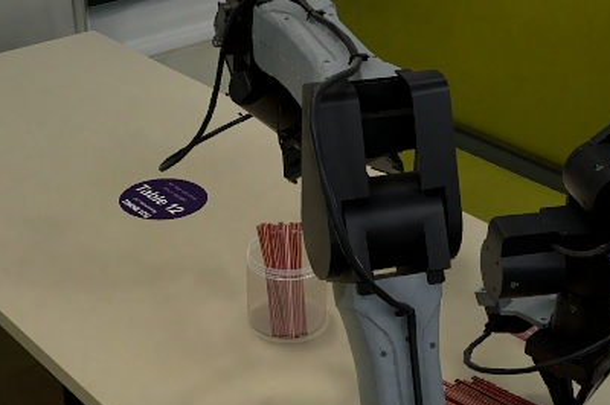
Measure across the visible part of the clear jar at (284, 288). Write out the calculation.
Physical size ≈ 8.8 cm
Edges: (247, 290), (326, 287)
Apparent size = √((326 - 247)² + (290 - 287)²) = 79 px
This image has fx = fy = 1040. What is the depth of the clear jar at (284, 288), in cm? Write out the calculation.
Depth = focal length · physical size / apparent size = 1040 · 8.8 / 79 = 115.8 cm
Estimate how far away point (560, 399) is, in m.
1.02
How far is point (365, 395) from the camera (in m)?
0.69
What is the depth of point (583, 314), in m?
0.94
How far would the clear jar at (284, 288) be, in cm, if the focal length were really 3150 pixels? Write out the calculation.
Depth = focal length · physical size / apparent size = 3150 · 8.8 / 79 = 350.9 cm
